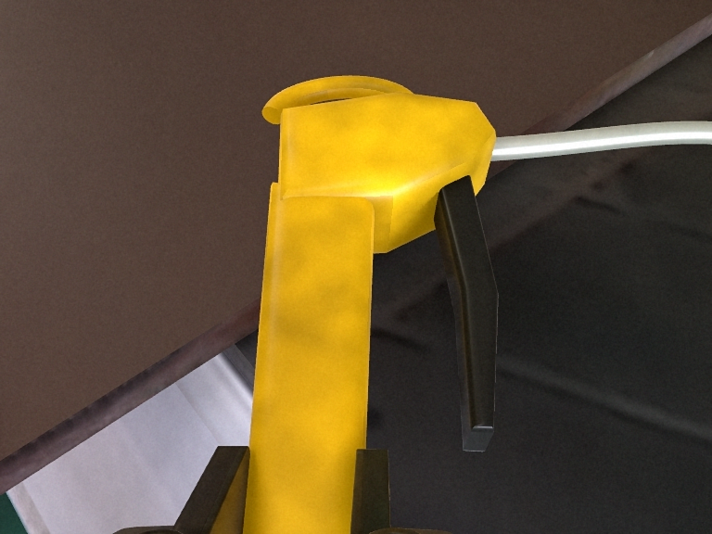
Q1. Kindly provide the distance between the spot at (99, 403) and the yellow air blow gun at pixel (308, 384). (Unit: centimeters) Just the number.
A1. 10.8

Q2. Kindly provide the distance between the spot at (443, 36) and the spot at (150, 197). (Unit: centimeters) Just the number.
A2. 15.6

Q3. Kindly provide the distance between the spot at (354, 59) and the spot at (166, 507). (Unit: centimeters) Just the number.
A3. 20.7

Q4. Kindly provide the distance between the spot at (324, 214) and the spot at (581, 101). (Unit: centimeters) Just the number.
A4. 18.9

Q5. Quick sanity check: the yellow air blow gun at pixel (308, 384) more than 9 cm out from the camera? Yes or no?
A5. Yes.

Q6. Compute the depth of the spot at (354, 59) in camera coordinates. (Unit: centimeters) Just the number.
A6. 34.4

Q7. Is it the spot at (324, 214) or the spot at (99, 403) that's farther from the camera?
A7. spot at (99, 403)

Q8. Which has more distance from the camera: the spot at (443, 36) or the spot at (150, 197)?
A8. spot at (443, 36)

